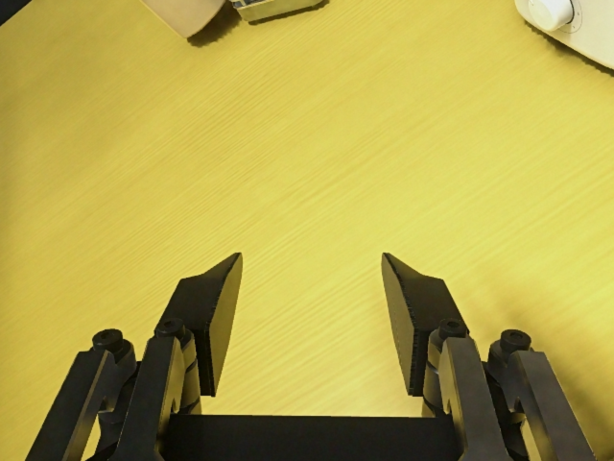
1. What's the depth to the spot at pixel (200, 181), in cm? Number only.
42.3
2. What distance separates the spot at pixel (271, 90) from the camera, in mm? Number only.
439
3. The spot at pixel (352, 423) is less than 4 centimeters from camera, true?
No.
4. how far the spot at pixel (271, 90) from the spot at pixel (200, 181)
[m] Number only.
0.100
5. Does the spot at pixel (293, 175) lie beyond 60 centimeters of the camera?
No.
